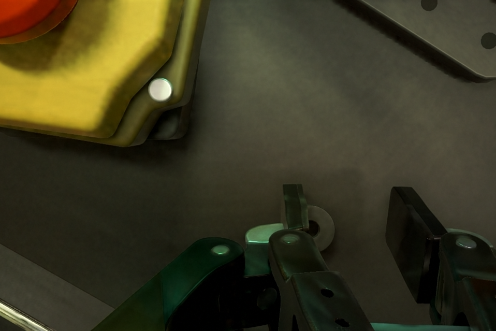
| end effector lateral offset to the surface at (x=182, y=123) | 5.8cm to the left. |
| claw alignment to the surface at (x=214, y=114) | 4.8cm to the left, then 2.8cm up. |
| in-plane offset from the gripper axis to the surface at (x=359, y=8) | 0.6cm to the right, then 6.8cm up. |
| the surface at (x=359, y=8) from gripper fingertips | 7.6cm. |
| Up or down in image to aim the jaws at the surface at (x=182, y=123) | Up. |
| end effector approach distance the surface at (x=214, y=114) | 2.7cm. |
